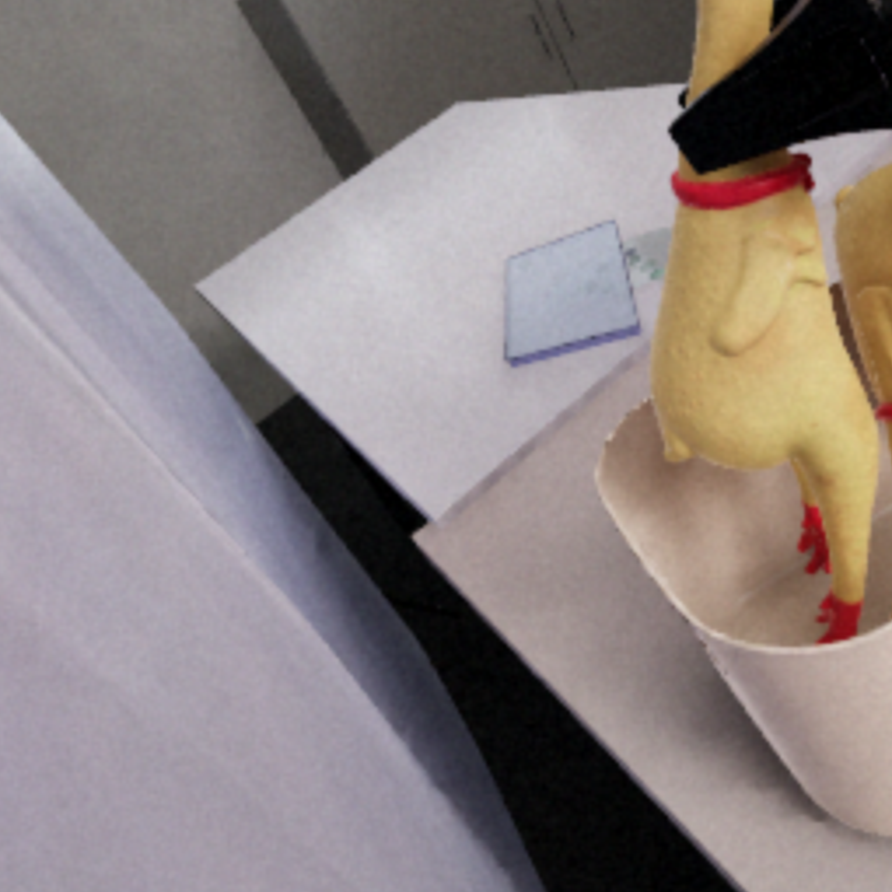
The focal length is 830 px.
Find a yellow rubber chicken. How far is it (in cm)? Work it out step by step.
Position in the image: (718, 365)
Endpoints: (657, 422), (856, 372)
Span in pixels = √((856 − 657)² + (422 − 372)²) = 205 px
Physical span ≈ 7.7 cm
Distance from the camera = focal length × physical span ÷ span in pixels = 830 × 7.7 ÷ 205 = 31.2 cm
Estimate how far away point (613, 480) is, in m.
0.41
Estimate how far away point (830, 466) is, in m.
0.31
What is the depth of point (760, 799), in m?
0.39
